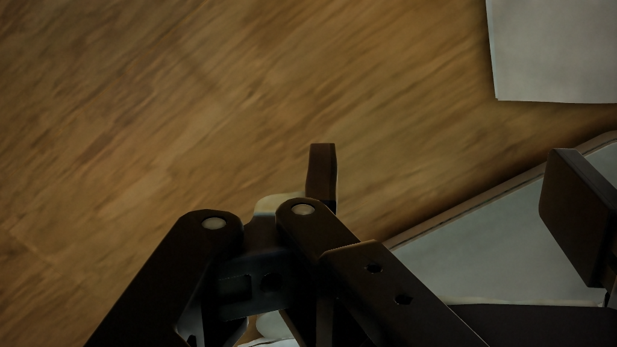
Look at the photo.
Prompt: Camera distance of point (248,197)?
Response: 29.4 cm or so.

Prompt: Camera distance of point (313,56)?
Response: 24.5 cm or so.

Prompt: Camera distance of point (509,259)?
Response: 27.9 cm or so.

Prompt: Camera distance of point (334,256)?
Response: 9.7 cm or so.

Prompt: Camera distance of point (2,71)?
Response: 26.3 cm or so.

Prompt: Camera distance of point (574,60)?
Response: 22.7 cm or so.

